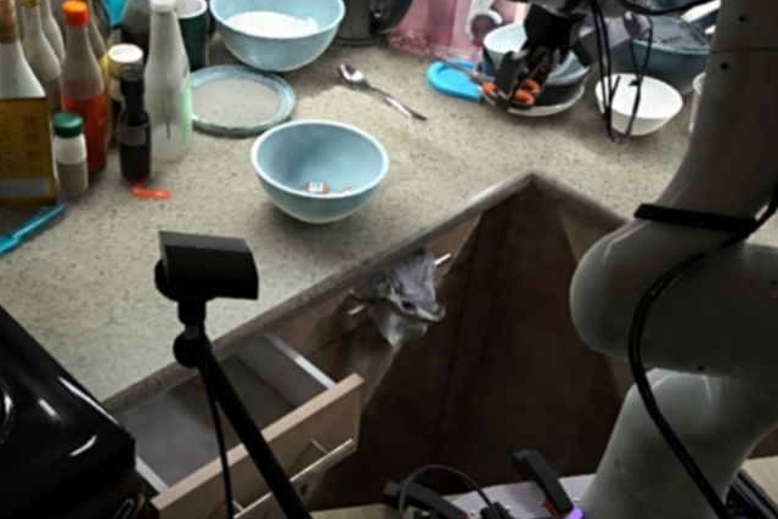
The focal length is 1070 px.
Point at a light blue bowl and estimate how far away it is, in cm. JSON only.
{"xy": [333, 156], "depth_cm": 151.2}
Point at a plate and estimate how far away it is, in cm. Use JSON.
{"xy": [263, 102], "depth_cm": 167.6}
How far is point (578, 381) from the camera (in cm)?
173.6
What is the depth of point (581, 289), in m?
0.84
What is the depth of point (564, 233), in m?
1.62
